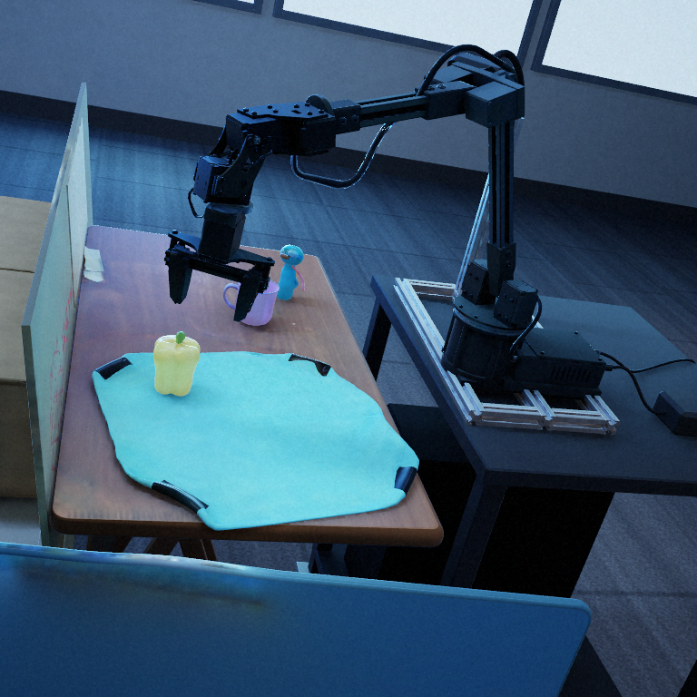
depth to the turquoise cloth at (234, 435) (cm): 85.2
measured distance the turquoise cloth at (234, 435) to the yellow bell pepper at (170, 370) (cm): 9.3
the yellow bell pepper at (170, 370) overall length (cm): 6.4
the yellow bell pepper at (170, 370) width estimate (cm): 4.3
